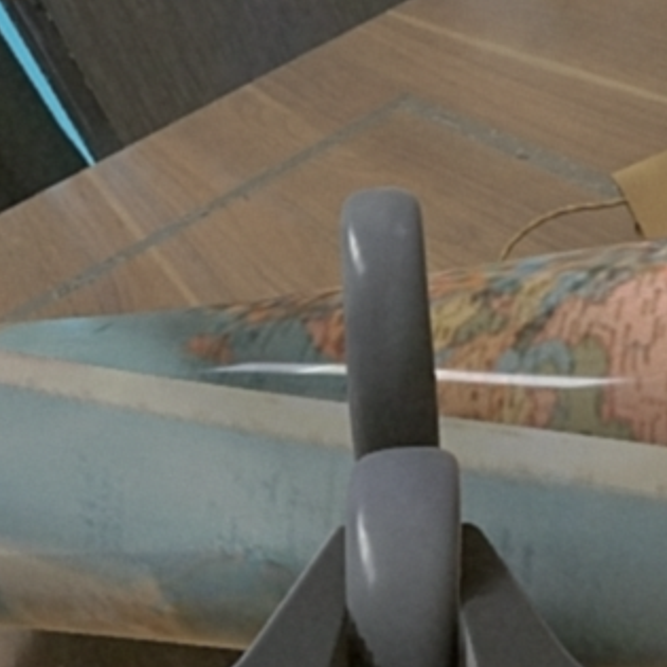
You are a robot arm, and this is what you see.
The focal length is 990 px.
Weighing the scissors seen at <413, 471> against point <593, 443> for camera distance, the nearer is the scissors seen at <413, 471>.
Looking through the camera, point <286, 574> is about 12 inches away.
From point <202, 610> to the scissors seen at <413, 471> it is 11 inches.
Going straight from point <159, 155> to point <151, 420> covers 26 inches.
